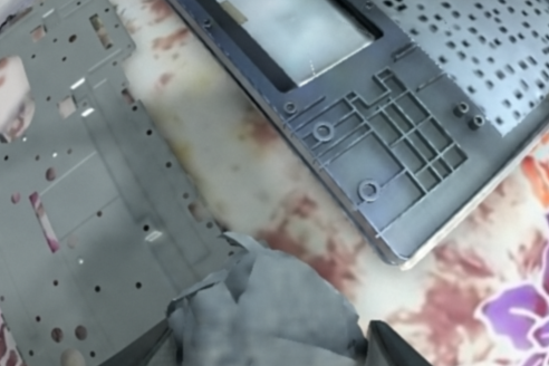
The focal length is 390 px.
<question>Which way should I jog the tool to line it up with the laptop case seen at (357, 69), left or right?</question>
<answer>Right</answer>
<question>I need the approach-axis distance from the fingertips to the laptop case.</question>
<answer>0.102 meters</answer>
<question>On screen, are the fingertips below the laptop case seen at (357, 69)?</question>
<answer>Yes</answer>
